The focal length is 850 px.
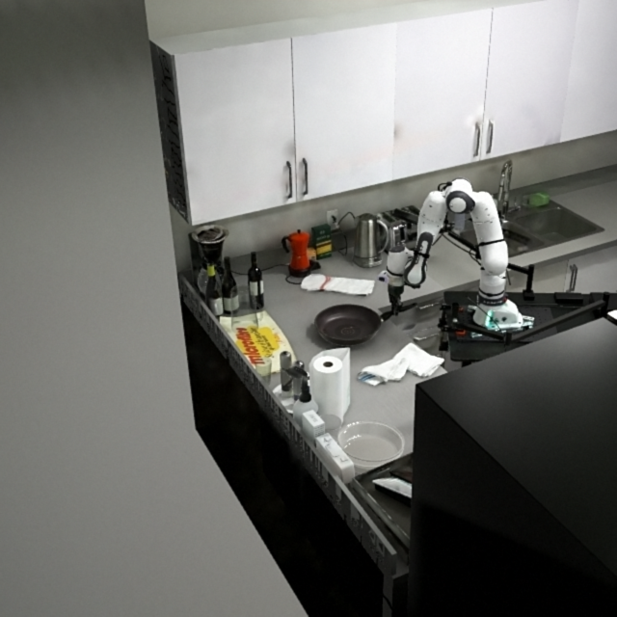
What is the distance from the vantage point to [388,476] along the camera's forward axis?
3.104m

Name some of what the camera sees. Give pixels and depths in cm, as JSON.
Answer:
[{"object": "white towel", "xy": [345, 287], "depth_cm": 436.0}, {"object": "cabinet door", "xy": [244, 150], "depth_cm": 385.5}, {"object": "bunched tea towel", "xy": [376, 376], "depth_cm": 370.2}, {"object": "steel electric kettle", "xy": [365, 222], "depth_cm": 444.4}, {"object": "dark frying pan", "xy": [358, 327], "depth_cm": 404.9}]

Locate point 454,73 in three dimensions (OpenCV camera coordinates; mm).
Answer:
(715, -1150, 4174)

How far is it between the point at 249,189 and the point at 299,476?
1342mm

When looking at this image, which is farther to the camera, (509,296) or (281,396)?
(509,296)

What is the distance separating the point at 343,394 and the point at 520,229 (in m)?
2.019

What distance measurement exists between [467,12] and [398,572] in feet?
8.638

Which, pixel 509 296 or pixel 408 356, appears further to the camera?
pixel 509 296

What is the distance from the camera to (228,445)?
4757 millimetres

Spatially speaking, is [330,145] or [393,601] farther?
[330,145]

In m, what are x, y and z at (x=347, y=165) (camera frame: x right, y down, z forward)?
(0.190, -0.696, 4.141)

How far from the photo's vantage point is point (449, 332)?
3.903 m

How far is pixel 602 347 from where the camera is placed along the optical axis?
7.790 ft

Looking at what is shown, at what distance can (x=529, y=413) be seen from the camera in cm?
214.6

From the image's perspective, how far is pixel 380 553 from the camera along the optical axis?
9.219 ft

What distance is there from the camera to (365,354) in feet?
12.678

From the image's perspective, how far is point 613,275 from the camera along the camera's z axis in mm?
4955

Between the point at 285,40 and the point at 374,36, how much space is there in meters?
0.446
